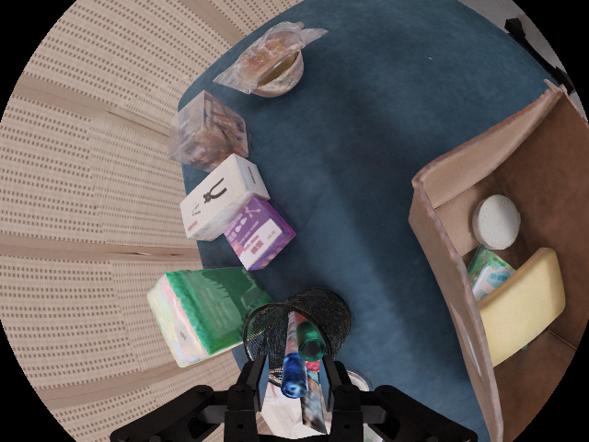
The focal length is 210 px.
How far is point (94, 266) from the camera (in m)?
0.518
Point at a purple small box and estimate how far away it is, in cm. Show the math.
Position in the image: (247, 238)
Opposite edges: (237, 255), (277, 212)
Apparent span = sqrt((277 - 237)^2 + (255 - 212)^2) = 59 px
Physical span: about 7.5 cm
Distance = focal length * physical span / apparent span = 210 * 7.5 / 59 = 26.7 cm
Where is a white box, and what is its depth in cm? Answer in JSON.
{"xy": [203, 224], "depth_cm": 27.6}
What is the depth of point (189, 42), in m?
0.529
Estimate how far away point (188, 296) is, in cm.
17.9
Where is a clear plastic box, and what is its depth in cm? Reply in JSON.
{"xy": [197, 140], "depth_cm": 24.7}
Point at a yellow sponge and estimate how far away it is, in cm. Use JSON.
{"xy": [499, 310], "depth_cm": 11.2}
